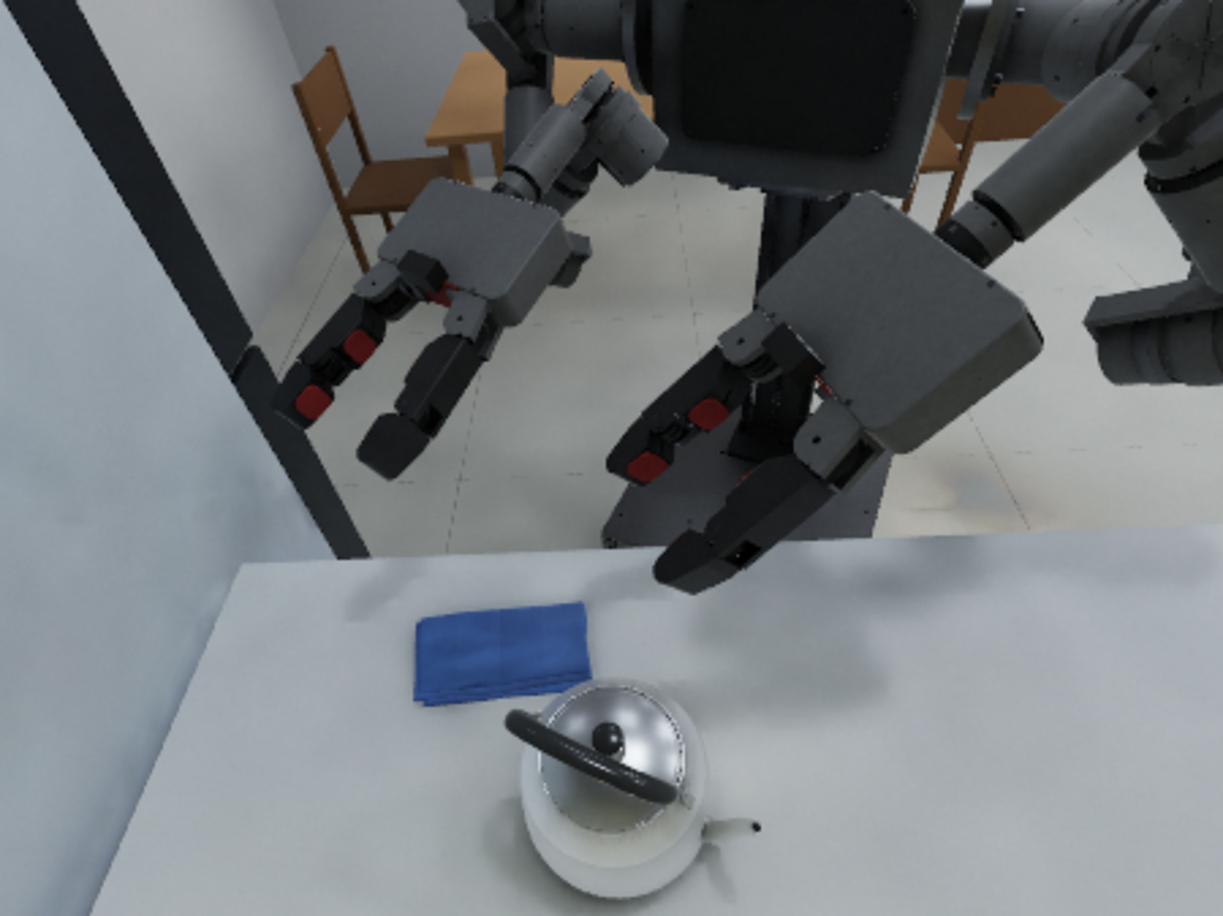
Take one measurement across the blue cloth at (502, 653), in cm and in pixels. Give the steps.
True span: about 17.4 cm
Opposite edges: (416, 662), (586, 645)
Span in the image = sqrt((586 - 416)^2 + (662 - 645)^2) = 171 px
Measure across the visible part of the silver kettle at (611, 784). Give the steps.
True span: about 15.0 cm
Opposite edges: (529, 828), (700, 738)
Span in the image = sqrt((700 - 529)^2 + (828 - 738)^2) = 193 px
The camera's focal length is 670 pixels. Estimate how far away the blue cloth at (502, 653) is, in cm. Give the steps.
Depth = focal length * true span / span in the image = 670 * 17.4 / 171 = 68.2 cm
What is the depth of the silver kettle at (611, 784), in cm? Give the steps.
Depth = focal length * true span / span in the image = 670 * 15.0 / 193 = 52.1 cm
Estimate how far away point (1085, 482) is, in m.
1.879
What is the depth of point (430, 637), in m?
0.695
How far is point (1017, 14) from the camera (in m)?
0.649
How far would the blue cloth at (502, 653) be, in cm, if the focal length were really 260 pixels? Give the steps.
Depth = focal length * true span / span in the image = 260 * 17.4 / 171 = 26.5 cm
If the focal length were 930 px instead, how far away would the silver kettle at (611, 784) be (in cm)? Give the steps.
Depth = focal length * true span / span in the image = 930 * 15.0 / 193 = 72.3 cm
